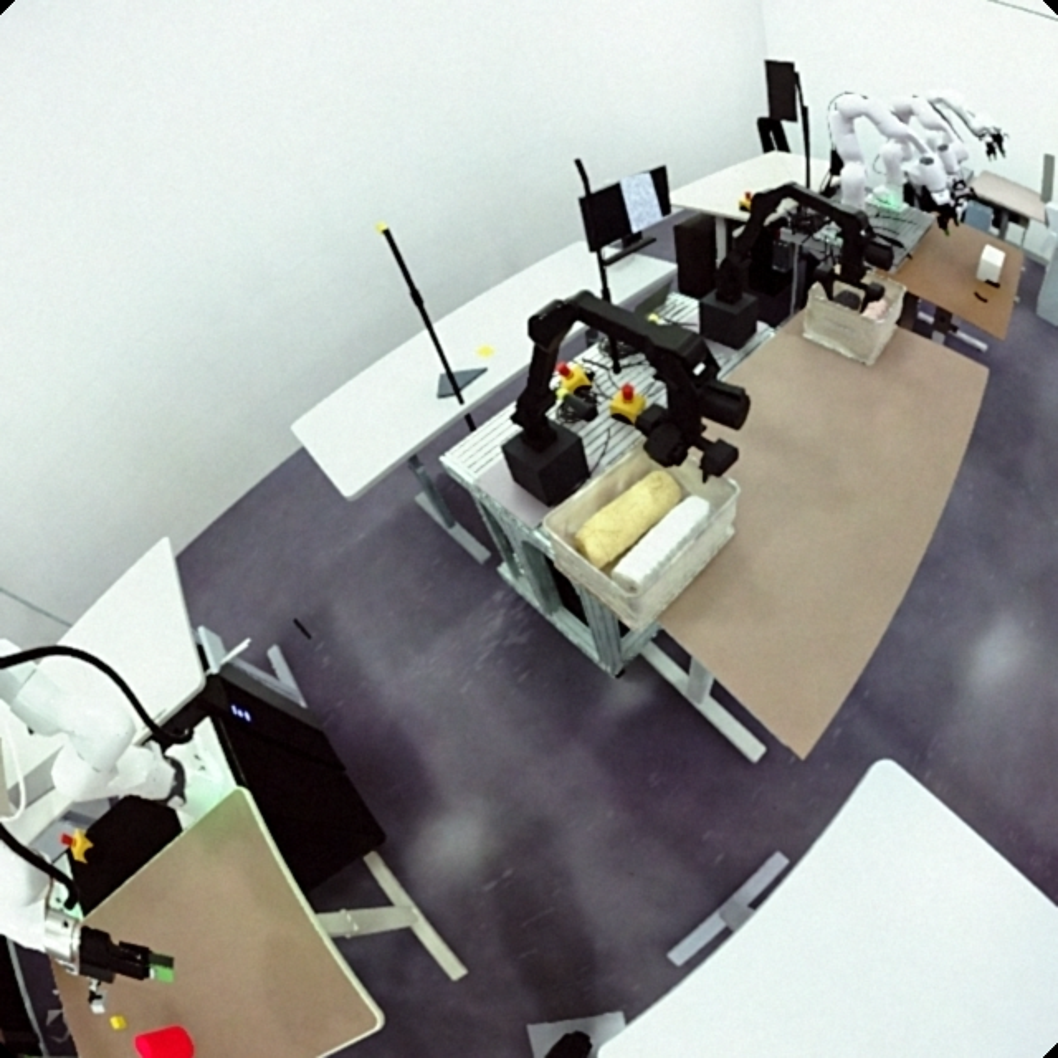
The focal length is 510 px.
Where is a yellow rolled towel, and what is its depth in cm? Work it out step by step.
Position in the image: (595, 534)
Edge pixels: (583, 553), (674, 480)
Span in the image = sqrt((674 - 583)^2 + (553 - 480)^2) = 117 px
Actual span ≈ 21.5 cm
Depth = focal length * actual span / span in the image = 510 * 21.5 / 117 = 93.7 cm
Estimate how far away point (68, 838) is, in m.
0.81
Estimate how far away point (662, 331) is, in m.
0.68
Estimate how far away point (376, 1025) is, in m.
0.58
